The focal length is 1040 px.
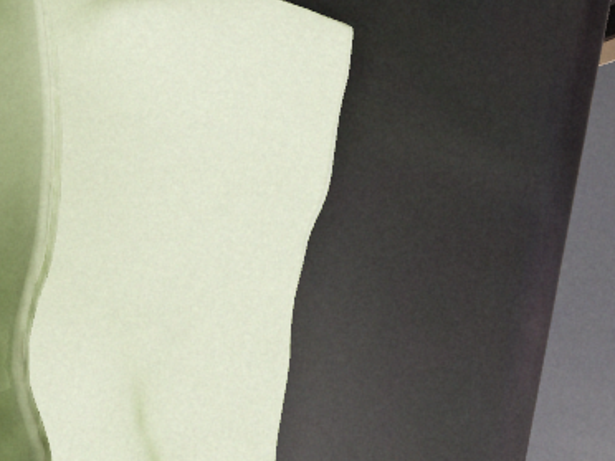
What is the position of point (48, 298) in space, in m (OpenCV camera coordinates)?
(-0.071, 0.019, 0.280)

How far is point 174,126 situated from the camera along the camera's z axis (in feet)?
0.989

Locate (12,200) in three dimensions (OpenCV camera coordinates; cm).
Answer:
(-4.0, -0.4, 13.7)

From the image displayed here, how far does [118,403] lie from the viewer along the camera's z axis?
28.9 centimetres

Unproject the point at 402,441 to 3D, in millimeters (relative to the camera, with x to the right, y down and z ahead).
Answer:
(30, 68, 333)

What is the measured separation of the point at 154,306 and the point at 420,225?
97 millimetres

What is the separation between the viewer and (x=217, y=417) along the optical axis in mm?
298

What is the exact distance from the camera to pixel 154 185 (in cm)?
29.9

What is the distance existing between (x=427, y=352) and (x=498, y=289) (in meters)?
0.035

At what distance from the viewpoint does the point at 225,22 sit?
0.990ft

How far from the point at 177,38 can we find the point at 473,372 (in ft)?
0.482

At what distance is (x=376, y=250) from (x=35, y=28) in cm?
20.3

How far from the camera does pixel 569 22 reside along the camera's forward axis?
14.90 inches

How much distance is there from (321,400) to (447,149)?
3.72 inches

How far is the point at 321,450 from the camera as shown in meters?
0.319

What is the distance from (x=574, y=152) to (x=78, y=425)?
200 millimetres

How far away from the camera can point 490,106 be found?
0.359m

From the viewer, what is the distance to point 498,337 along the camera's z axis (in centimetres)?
35.3
